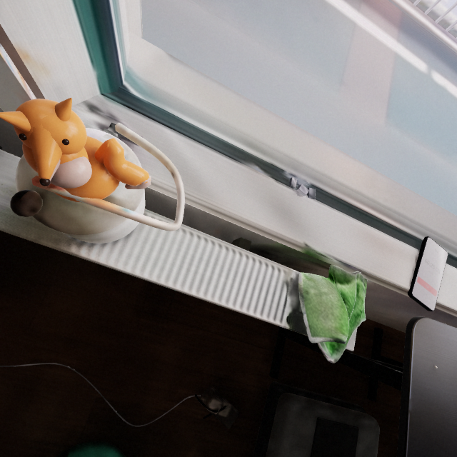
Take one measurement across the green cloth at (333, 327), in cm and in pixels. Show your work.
Real size ≈ 16.9 cm
Edges: (333, 265), (333, 362)
Size in the image = 362 - 265 = 97 px
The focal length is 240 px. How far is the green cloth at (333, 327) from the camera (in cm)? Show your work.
Depth = focal length * real size / size in the image = 240 * 16.9 / 97 = 41.8 cm
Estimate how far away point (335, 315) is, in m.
0.395
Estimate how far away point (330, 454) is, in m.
0.878
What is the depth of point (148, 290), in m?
0.979
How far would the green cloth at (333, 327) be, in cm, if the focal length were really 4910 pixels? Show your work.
Depth = focal length * real size / size in the image = 4910 * 16.9 / 97 = 855.5 cm
